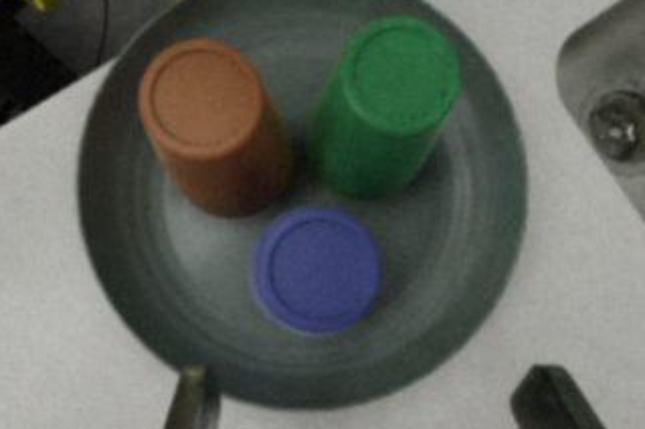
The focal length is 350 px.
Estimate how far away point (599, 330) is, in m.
0.23
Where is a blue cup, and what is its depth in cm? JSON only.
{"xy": [336, 270], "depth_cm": 14.1}
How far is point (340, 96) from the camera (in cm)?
14.8
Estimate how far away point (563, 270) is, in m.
0.23
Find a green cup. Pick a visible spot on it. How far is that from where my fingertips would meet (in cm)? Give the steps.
Where the fingertips would meet: pixel (362, 343), depth ≈ 10.7 cm
Green cup: pixel (403, 110), depth ≈ 14.5 cm
Forward = object depth − fingertip depth = 14.5 − 10.7 = 3.8 cm
Right of the fingertips ≈ 2.4 cm
Down from the fingertips ≈ -8.7 cm
Straight-line distance = √(forward² + right² + down²) = √(3.8² + 2.4² + (-8.7)²) = 9.8 cm
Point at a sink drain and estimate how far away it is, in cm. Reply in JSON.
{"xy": [623, 128], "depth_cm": 42.3}
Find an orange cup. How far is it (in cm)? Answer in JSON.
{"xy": [221, 100], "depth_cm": 14.3}
